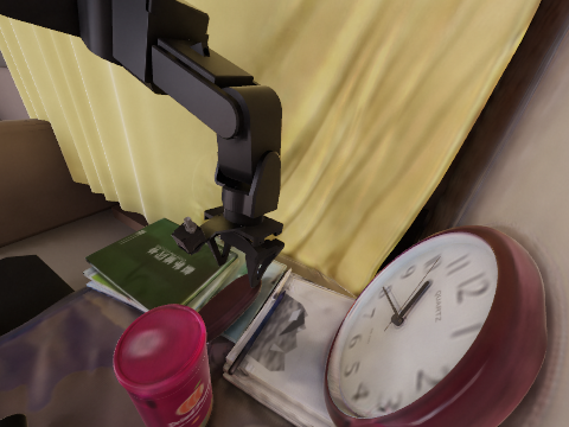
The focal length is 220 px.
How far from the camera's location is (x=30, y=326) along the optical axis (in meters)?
0.329

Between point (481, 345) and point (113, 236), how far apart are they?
1.569 m

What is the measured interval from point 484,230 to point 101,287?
598mm

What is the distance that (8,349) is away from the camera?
0.297 m

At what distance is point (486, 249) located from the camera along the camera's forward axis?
24.0cm

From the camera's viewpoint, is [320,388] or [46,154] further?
[46,154]

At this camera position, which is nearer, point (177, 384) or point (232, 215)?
point (177, 384)

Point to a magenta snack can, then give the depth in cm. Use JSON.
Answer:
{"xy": [190, 406], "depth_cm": 21.5}

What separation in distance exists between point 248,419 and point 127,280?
307mm

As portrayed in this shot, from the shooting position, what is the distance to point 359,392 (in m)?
0.241

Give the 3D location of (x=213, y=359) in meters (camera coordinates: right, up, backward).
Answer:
(-0.115, -0.229, -0.336)

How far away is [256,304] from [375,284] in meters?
0.212

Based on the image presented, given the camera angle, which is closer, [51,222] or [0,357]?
[0,357]

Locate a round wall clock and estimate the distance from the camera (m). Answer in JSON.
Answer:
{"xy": [459, 357], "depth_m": 0.179}

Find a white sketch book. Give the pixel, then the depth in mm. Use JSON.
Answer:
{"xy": [307, 322], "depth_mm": 382}

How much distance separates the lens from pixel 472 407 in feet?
0.477

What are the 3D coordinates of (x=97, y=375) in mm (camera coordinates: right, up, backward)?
(-272, -233, -292)

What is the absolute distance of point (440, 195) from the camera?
641mm

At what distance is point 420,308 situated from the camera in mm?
258

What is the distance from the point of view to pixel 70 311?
361 mm
